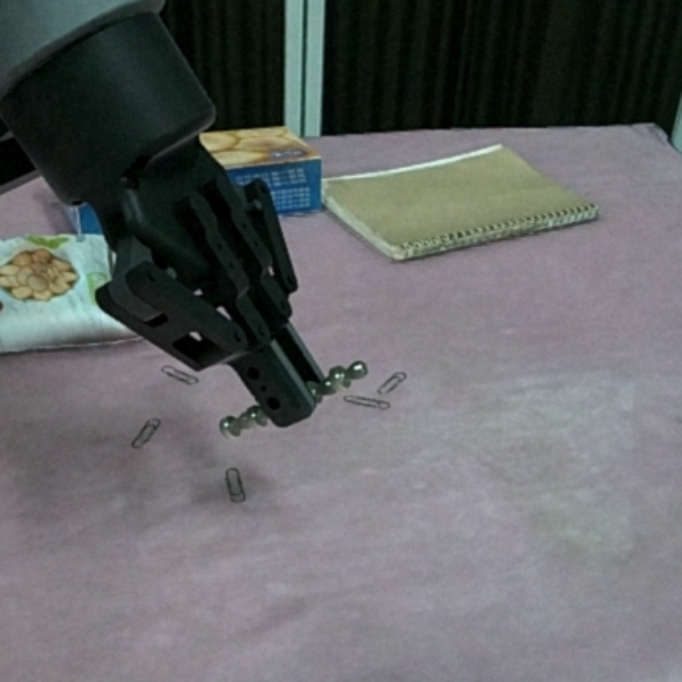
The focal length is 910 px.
Input: Am I right that the brown spiral notebook at pixel (516, 204) is closer to the camera than the surface at (179, 184), or not?
Output: nope
Input: Am I right that the surface at (502, 179) is closer to the camera than the dark segmented rod at pixel (358, 367), or not?
Output: nope
Input: Range to the surface at (181, 298), in cm? Tell me briefly.
Output: Approximately 35 cm.
Input: How far into the scene is the surface at (92, 62), counting from the camera, in cm? Tell me briefly.
Output: It's about 34 cm away.
Input: Camera-to-surface at (106, 141) range, in cm? Tell me briefly.
Output: Its depth is about 35 cm.
Input: What is the distance between the surface at (60, 127) and the surface at (502, 179), measured point to point, in cm? Tell me briefly.
Output: I'd say 56 cm.
